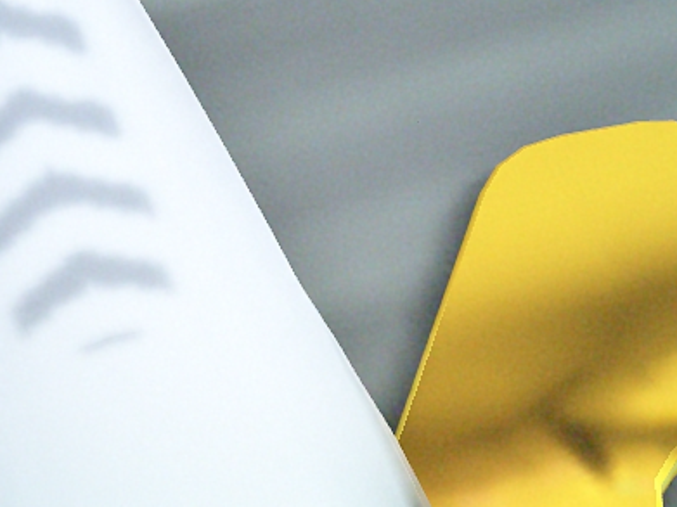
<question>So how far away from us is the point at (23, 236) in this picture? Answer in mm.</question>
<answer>483 millimetres</answer>
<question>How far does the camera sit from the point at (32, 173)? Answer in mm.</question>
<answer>486 millimetres</answer>
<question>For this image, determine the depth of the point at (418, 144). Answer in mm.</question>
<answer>587 millimetres</answer>
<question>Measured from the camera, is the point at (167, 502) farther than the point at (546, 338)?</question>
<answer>no</answer>
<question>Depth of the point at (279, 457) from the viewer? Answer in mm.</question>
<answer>476 millimetres</answer>
